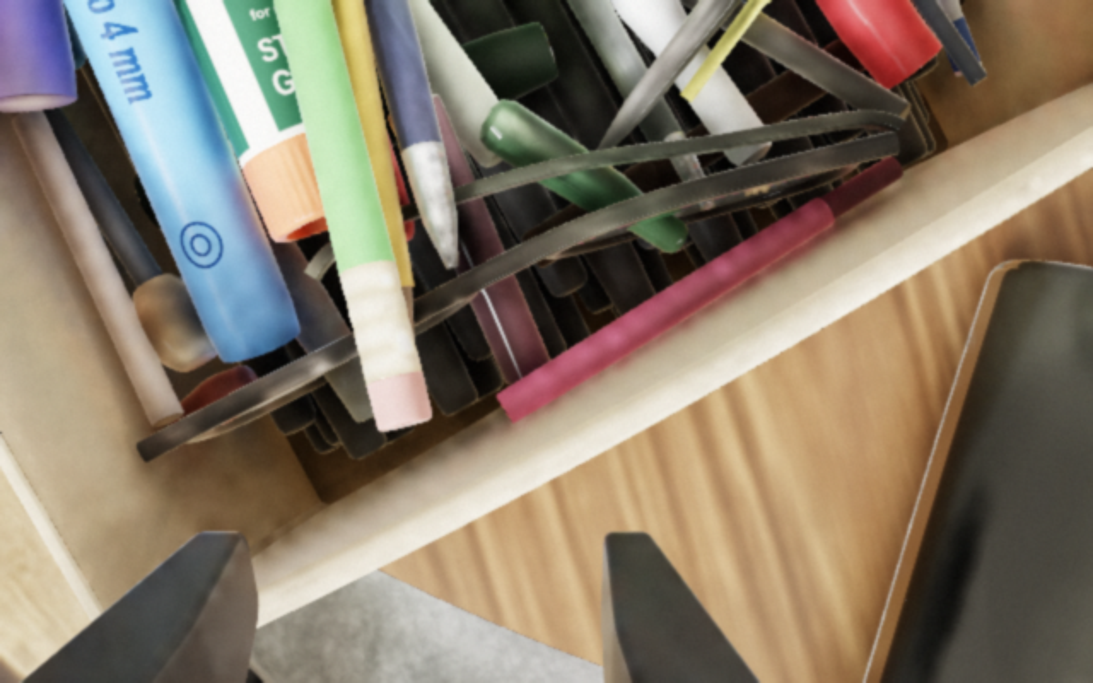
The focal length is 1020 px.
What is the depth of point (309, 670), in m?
0.77
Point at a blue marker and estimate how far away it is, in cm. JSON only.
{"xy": [166, 98], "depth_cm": 17.3}
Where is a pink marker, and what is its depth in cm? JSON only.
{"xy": [748, 256], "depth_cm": 19.4}
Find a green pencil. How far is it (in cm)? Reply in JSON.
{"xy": [369, 251], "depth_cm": 16.3}
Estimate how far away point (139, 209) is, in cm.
22.9
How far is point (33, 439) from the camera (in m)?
0.15
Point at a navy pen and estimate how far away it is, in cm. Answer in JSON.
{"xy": [388, 43], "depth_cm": 17.5}
